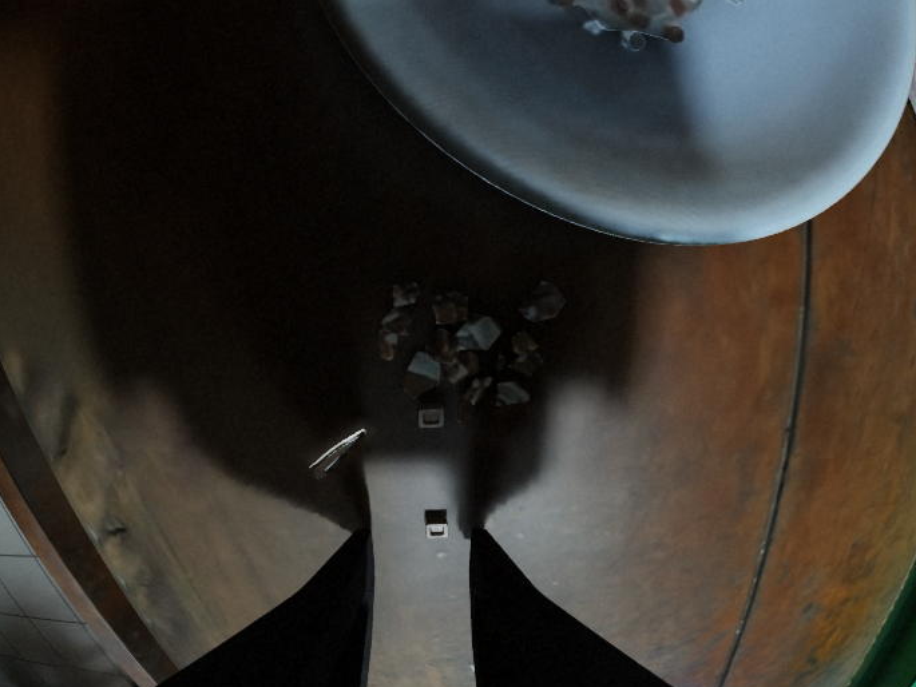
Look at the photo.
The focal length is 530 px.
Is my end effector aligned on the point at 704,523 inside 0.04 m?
nope
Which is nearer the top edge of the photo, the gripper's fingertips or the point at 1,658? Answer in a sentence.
The gripper's fingertips are closer to the top edge than the point at 1,658.
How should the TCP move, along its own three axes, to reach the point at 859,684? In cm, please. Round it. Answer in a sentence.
In the gripper's frame, the offset from the fingertips to the point at 859,684 is 22 cm to the right, 13 cm down and 1 cm forward.
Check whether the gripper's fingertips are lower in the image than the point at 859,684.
Nope.
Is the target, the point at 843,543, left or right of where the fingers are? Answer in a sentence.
The lateral correction needed for the point at 843,543 is to the right.
